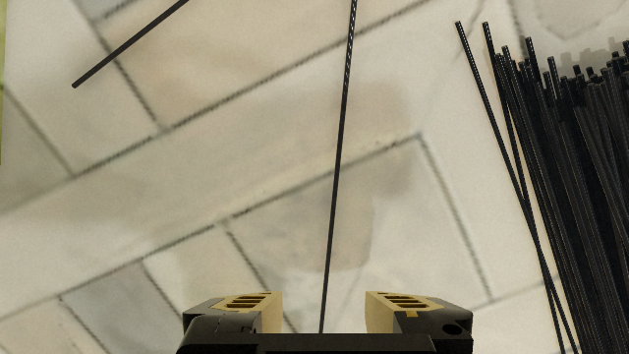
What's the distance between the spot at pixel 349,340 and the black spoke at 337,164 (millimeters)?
About 113 mm

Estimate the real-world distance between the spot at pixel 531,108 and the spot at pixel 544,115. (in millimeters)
About 8 mm

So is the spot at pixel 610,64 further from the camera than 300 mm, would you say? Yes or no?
No

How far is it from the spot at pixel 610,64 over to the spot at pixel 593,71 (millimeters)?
About 15 mm

